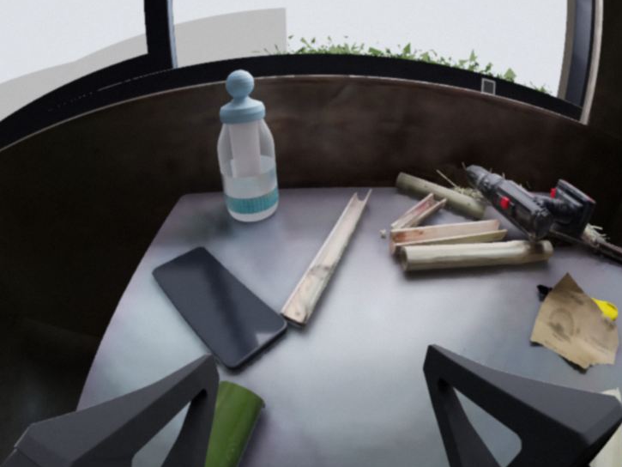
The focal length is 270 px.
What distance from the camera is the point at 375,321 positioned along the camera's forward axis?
26.8 cm

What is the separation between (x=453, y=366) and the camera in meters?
0.074

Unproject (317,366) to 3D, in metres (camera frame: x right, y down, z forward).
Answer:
(0.005, 0.122, 0.230)

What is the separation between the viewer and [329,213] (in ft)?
1.410

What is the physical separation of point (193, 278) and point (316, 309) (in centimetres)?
15.1

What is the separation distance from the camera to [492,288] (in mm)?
290

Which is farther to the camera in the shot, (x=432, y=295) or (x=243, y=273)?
(x=243, y=273)

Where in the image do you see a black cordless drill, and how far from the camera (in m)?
(540,209), 0.287 m

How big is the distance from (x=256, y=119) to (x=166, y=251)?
225 millimetres

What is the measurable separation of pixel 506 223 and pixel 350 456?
0.442 m

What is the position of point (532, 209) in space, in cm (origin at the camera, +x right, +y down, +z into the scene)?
(31.3, -3.3, 29.6)

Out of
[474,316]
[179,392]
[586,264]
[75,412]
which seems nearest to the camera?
[75,412]

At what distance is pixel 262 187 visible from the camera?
38.1cm

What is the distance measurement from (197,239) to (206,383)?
328 millimetres

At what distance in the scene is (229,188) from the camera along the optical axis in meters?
0.377

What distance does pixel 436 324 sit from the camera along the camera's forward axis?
0.258 m

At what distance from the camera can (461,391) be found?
0.067 metres

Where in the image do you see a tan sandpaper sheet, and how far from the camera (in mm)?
(581,339), 201 mm

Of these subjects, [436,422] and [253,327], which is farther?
[253,327]

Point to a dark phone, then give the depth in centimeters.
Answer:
(244, 318), 26.3 centimeters

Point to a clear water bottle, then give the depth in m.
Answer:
(239, 159), 0.344 m
